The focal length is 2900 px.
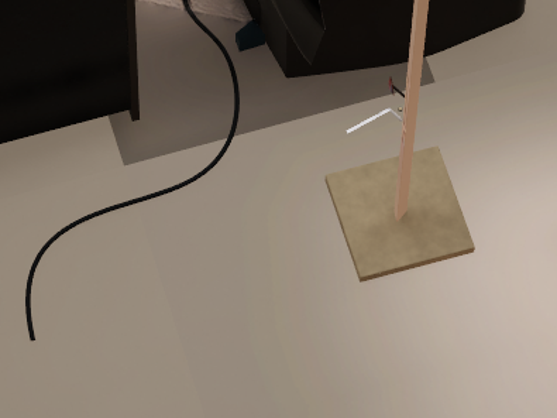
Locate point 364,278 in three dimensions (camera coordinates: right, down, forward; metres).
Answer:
(0.128, 0.104, 4.313)

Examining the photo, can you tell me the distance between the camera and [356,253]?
4.323 meters

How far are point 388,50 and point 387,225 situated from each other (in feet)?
0.939

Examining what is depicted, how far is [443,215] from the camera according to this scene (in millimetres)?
4354

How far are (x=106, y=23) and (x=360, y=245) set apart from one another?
52.0 centimetres

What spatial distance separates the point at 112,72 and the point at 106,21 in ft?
0.494

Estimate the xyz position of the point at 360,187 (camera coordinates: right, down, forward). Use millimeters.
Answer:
(123, -33, 4373)

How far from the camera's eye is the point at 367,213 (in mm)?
4353

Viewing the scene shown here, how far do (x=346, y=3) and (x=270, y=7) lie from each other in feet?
0.456

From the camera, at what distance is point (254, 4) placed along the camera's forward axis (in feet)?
14.668

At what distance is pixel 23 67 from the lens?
164.91 inches

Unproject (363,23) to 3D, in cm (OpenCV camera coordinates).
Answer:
(12.7, -27.9, 436.5)

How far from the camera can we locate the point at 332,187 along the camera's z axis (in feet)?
14.344

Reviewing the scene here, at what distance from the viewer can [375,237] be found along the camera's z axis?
4335mm

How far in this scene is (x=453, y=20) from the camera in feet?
14.542

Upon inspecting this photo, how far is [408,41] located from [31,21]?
2.137ft

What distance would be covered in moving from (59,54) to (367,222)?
535 mm

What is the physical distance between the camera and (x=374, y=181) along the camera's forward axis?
14.362 ft
